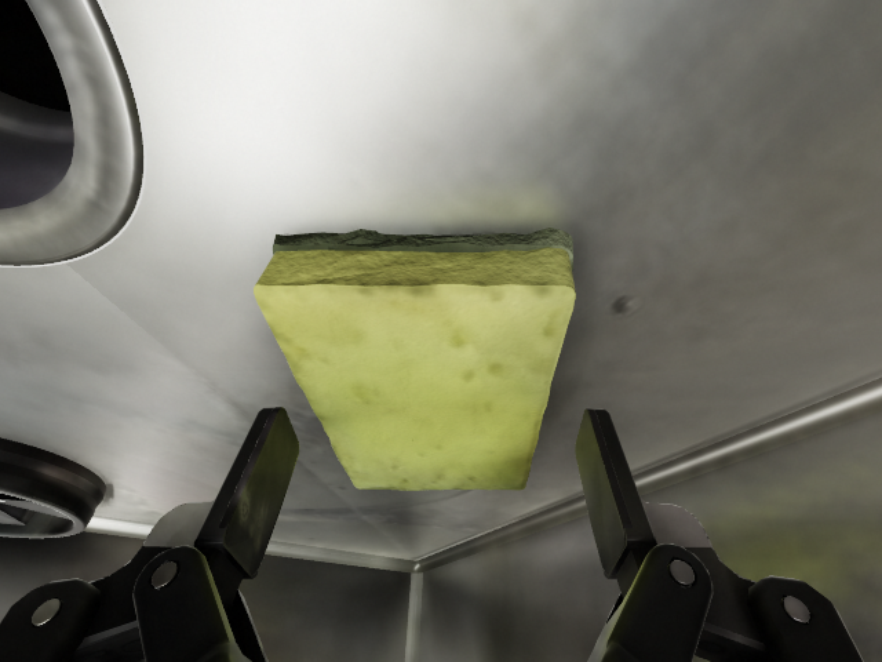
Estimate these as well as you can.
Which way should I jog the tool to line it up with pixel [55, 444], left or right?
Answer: Looks like left.
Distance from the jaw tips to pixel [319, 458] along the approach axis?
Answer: 0.02 meters along the approach axis.
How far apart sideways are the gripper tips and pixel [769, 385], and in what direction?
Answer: Roughly 0.11 meters right for pixel [769, 385].
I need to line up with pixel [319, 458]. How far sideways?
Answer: Roughly 0.06 meters left.
